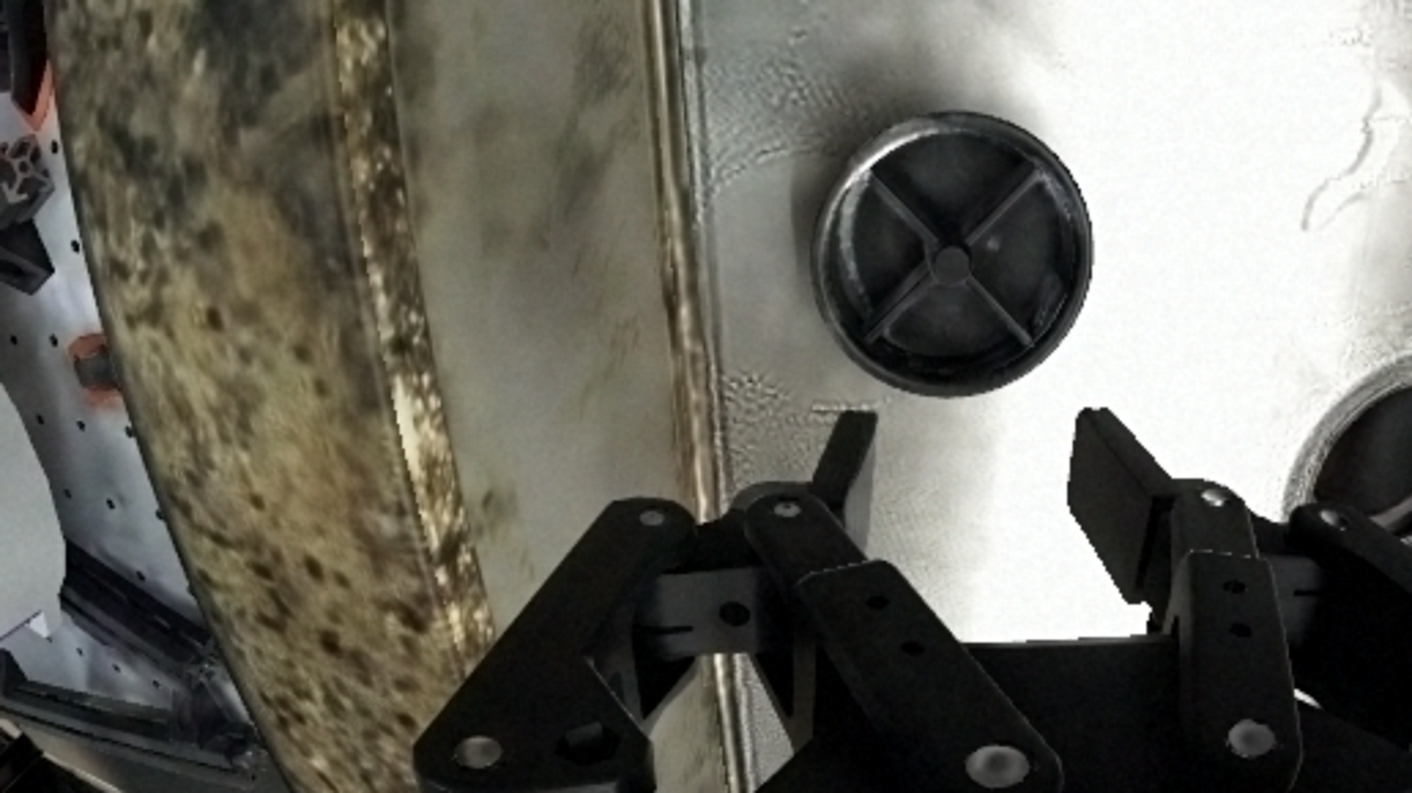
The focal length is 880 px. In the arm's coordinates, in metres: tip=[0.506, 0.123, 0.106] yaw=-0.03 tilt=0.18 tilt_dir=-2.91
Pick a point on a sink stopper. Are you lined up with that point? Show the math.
Sink stopper: at (953, 280)
Going straight down, the gripper lands at: (975, 288)
Error right in the picture ≈ -0.006 m
Error up in the picture ≈ 0.008 m
Picture right, in the arm's axes = (cos(yaw), sin(yaw)) = (cos(-0.03), sin(-0.03)) = (1.000, -0.030)
Picture up, in the arm's axes = (-sin(yaw), cos(yaw)) = (0.030, 1.000)
Move = error right × picture right + error up × picture up = -0.006 × (1.000, -0.030) + 0.008 × (0.030, 1.000) = (-0.006, 0.008) m
New position = tip + move = (0.506, 0.123) + (-0.006, 0.008) = (0.500, 0.131) m
Length of the move = √((-0.006)² + 0.008²) = 0.010 m
Lined up (within 0.02 m)? 0.010 < 0.02, so yes
